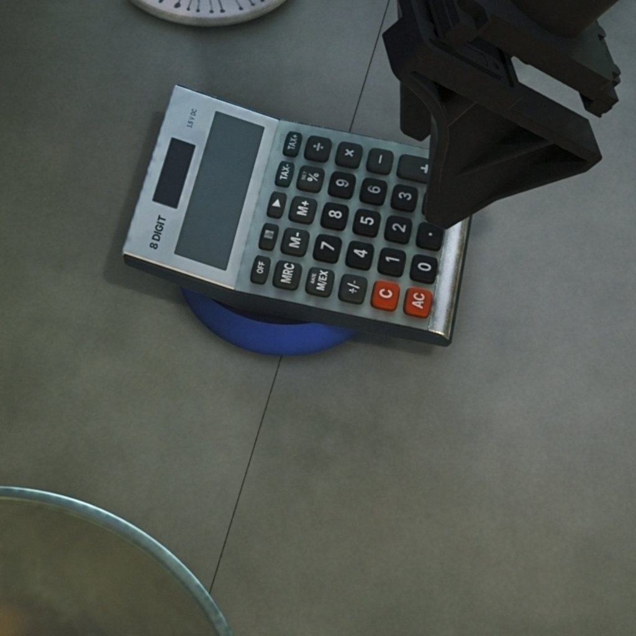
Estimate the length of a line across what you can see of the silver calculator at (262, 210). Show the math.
Real span ≈ 14.2 cm
Opposite edges: (144, 180), (464, 262)
Span in pixels = √((464 − 144)² + (262 − 180)²) = 330 px
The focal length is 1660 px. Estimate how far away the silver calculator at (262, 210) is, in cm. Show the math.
Distance = focal length × real span / span in pixels = 1660 × 14.2 / 330 = 71.4 cm
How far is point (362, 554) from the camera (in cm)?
67.6
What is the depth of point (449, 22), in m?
0.560
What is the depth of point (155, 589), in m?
0.594
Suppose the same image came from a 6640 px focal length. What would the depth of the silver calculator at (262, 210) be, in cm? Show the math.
Distance = focal length × real span / span in pixels = 6640 × 14.2 / 330 = 285.7 cm
